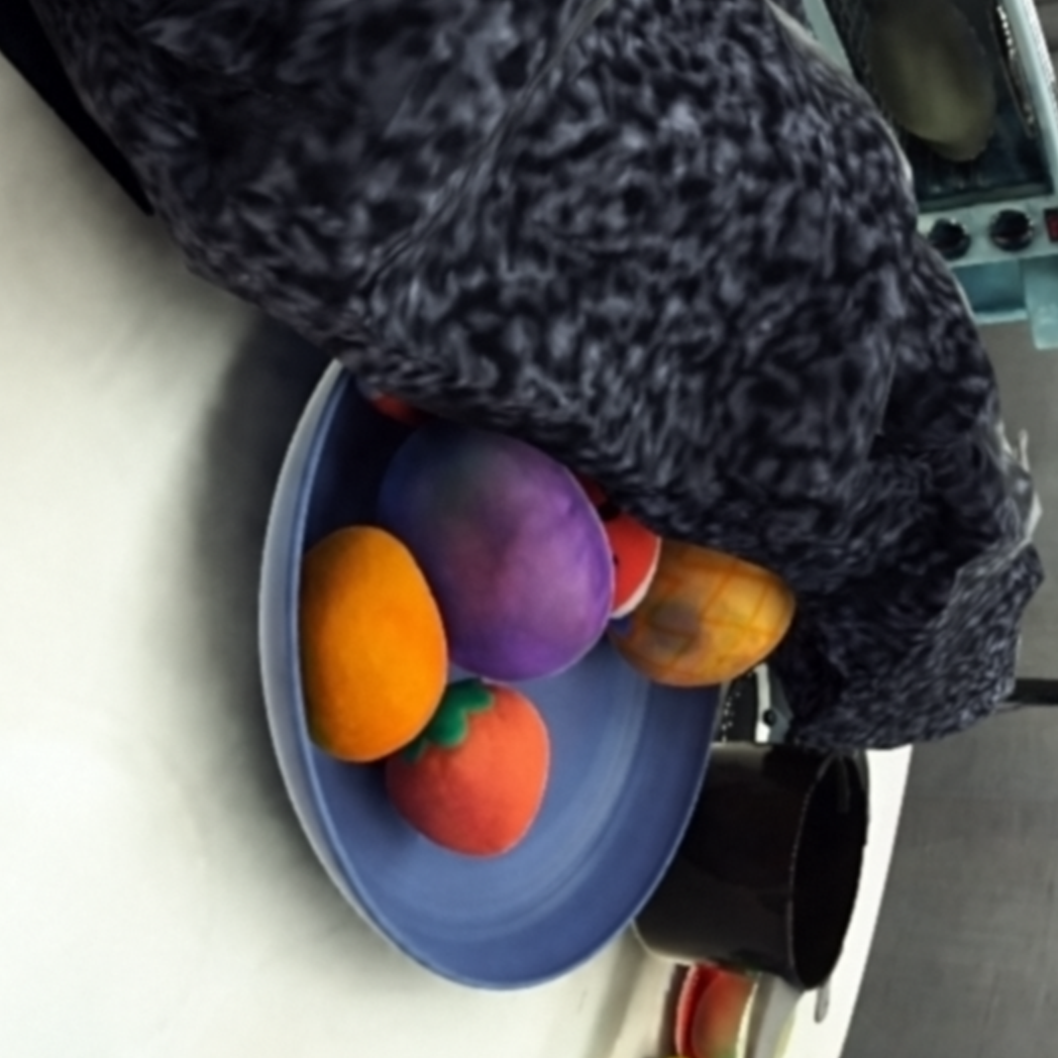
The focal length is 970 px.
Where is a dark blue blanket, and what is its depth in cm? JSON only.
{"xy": [591, 254], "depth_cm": 23.6}
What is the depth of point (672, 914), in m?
0.395
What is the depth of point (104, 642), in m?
0.237
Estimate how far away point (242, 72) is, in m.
0.171
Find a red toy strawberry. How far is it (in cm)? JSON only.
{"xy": [474, 767], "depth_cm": 26.3}
